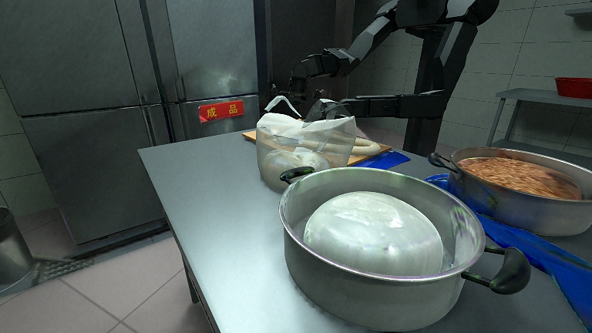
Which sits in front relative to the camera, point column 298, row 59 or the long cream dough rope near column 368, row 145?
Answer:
The long cream dough rope near column 368, row 145.
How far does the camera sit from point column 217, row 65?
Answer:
Approx. 155 cm.
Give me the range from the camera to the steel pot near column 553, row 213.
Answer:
Approx. 47 cm.
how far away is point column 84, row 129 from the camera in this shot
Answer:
Approx. 129 cm.
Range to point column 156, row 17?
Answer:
Approx. 130 cm.
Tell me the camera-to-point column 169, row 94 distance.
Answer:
Approx. 146 cm.
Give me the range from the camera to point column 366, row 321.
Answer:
Approx. 32 cm.
